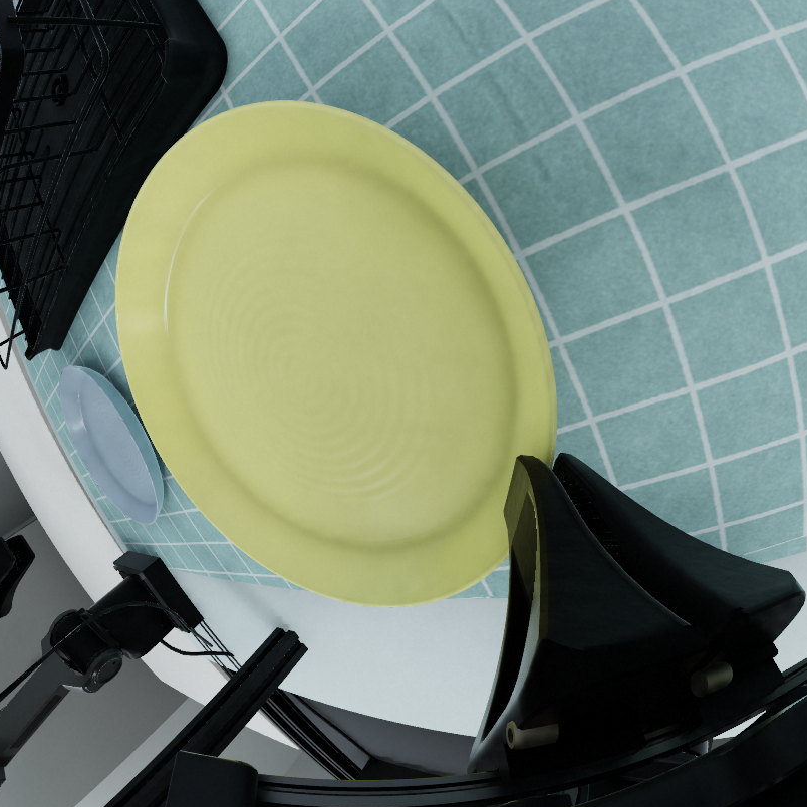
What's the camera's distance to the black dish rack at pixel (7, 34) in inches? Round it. around 4 inches
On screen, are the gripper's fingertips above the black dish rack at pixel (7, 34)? no
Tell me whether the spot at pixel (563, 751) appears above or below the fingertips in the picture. below
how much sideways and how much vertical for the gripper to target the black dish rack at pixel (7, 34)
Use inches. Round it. left by 8 inches, up by 6 inches
